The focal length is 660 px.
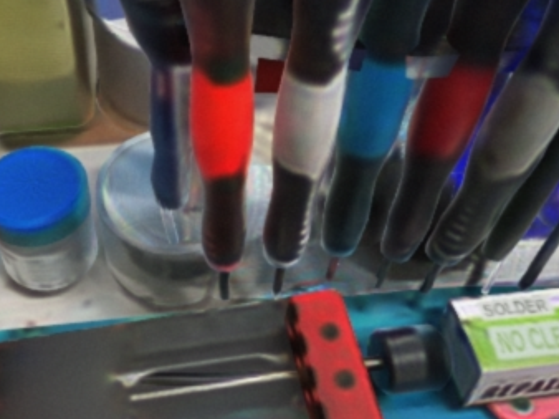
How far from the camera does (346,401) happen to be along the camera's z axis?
154mm

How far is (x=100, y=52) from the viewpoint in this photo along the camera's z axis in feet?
0.746

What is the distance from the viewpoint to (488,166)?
0.512ft

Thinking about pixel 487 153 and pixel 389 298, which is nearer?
pixel 487 153

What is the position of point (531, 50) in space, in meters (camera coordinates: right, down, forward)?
(0.048, -0.031, 0.137)

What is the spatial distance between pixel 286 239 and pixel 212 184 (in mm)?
27

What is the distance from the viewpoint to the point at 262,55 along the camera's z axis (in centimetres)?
13.8

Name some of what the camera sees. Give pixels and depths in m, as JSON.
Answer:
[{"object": "repair flux box", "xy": [513, 363], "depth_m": 0.170}]

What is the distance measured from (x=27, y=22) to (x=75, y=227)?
74 millimetres

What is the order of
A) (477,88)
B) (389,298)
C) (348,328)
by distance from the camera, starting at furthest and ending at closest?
(389,298) > (348,328) > (477,88)

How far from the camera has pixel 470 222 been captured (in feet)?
0.562

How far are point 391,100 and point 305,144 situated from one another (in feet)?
0.065

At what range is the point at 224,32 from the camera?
0.121 meters

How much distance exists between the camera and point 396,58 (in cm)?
13.5

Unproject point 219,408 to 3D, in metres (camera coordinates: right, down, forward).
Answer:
(-0.015, 0.048, 0.160)

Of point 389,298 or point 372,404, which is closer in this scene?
point 372,404

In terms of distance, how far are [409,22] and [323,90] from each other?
0.020m

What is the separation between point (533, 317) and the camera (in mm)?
179
